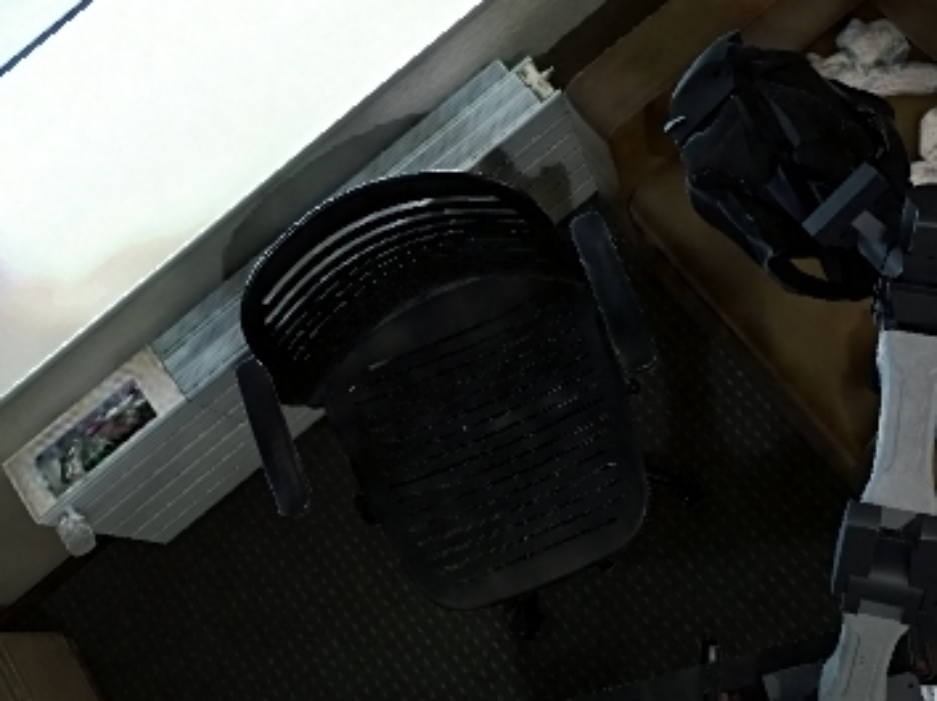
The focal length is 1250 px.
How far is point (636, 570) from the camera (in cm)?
232.5
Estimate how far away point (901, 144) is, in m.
1.517
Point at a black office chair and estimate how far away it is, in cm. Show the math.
Pixel: (316, 379)
Opposite edges: (266, 473), (654, 343)
Size in pixels = √((654 − 266)² + (473 − 343)²) = 409 px
Actual size ≈ 57.8 cm
Distance from the camera = focal length × actual size ÷ size in pixels = 1250 × 57.8 ÷ 409 = 176.7 cm
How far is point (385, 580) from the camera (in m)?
2.423
